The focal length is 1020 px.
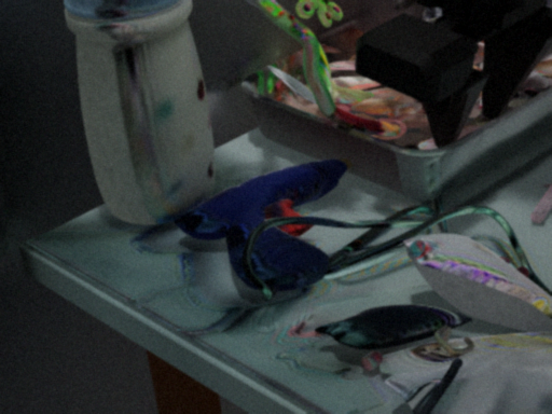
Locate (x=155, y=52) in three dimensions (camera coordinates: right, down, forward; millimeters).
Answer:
(-72, -92, 606)

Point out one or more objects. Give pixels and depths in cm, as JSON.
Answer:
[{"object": "long pink strip", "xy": [539, 214], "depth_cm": 62.7}, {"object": "curved multicolored band", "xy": [275, 11], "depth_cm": 62.0}, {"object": "white bottle", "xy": [166, 174], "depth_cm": 64.2}, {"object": "dark looped cord", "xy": [247, 252], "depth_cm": 55.1}, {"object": "metal tray", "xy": [510, 134], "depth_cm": 68.7}]

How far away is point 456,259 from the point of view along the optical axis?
535mm

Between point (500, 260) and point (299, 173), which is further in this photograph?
point (299, 173)

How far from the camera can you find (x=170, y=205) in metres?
0.656

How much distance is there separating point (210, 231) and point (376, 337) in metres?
0.147

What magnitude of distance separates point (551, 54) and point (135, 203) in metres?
0.371

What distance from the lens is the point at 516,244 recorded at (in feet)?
1.952

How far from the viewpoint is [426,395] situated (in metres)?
0.480

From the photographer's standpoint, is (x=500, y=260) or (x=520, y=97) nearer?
(x=500, y=260)

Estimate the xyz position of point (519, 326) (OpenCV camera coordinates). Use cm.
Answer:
(12.9, 6.3, 54.1)

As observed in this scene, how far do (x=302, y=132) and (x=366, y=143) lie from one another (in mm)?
62

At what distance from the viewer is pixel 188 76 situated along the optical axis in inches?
24.69

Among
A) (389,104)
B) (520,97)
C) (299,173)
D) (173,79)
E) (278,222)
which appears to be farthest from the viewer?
(520,97)

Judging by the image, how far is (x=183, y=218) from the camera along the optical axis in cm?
63.7

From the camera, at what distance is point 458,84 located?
59.3cm

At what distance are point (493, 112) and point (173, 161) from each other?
228 millimetres

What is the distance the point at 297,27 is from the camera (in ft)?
2.022
